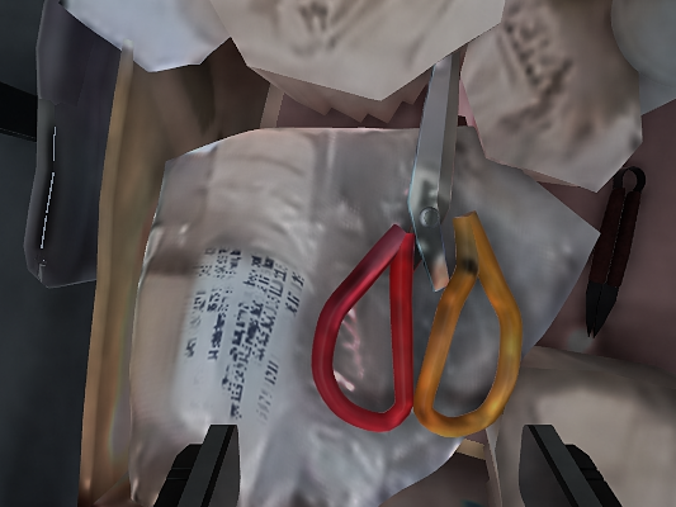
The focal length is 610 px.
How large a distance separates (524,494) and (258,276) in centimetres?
15.6

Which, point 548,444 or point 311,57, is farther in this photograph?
point 311,57

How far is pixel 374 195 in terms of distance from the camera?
0.993 feet

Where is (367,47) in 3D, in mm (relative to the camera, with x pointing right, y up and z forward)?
(13, 93, 276)

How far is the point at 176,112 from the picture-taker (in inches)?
13.35

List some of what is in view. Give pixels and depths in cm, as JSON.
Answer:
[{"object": "dark red thread snips", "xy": [617, 221], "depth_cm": 36.1}]

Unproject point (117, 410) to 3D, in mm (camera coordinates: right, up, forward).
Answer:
(-114, -81, 317)

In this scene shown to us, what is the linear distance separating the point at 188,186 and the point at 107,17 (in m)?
0.084

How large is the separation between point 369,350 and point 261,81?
28.5 cm

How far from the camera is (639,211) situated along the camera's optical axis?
369 millimetres

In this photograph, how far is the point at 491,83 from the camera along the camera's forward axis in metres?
0.277

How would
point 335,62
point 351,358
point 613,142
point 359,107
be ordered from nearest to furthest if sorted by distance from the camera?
point 613,142 < point 335,62 < point 351,358 < point 359,107

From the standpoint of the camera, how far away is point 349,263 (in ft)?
0.990

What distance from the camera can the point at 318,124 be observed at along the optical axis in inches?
15.18

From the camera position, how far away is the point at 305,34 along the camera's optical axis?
271mm

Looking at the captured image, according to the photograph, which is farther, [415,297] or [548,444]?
[415,297]

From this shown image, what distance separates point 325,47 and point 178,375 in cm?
16.5

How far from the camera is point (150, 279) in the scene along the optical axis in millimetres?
303
